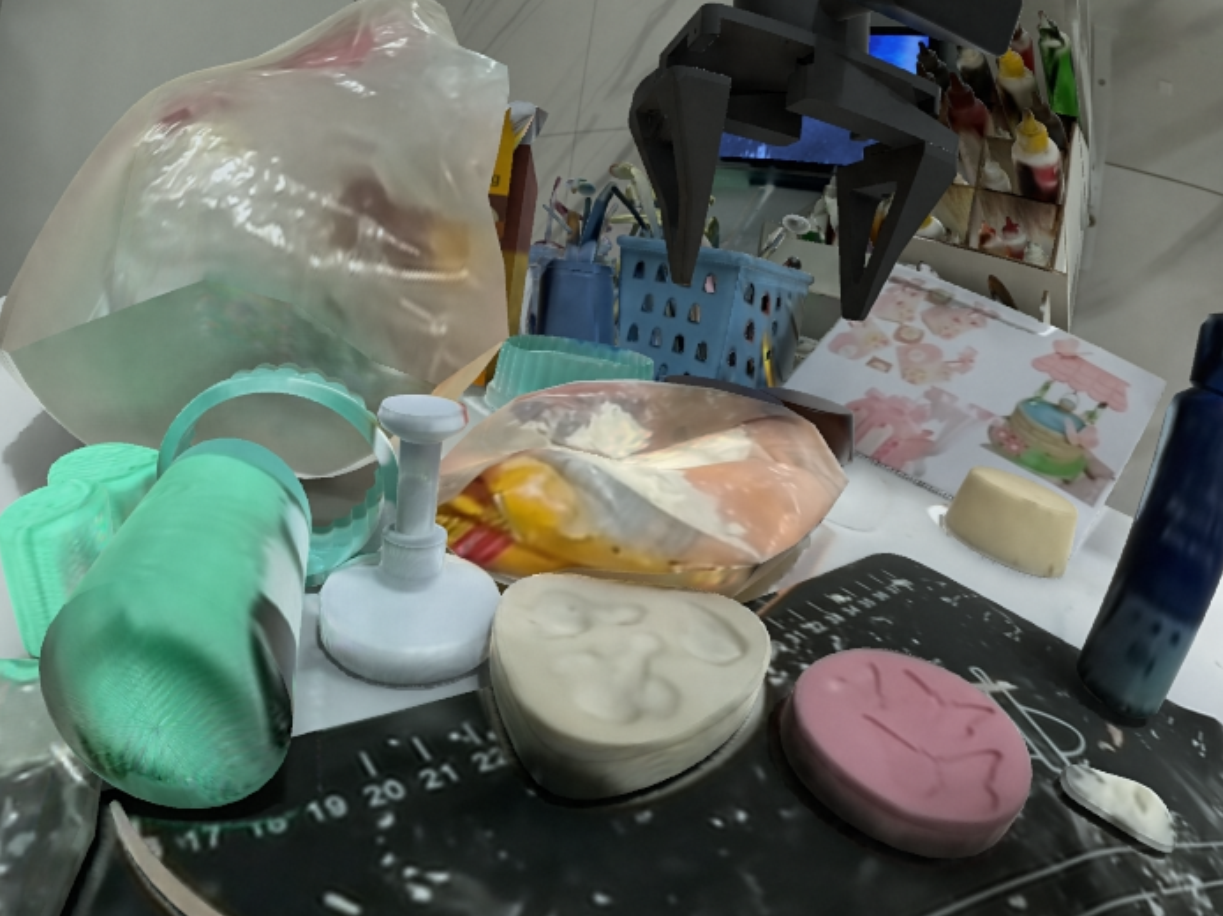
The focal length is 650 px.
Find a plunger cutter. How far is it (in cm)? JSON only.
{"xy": [418, 606], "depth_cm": 12.1}
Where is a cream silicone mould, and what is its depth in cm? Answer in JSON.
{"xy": [696, 666], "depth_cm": 11.6}
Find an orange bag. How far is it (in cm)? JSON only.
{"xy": [527, 467], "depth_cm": 16.0}
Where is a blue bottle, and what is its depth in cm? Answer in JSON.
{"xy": [1130, 649], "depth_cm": 12.0}
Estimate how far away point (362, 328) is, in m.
0.144
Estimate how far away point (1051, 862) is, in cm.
8.3
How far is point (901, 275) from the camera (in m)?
0.407
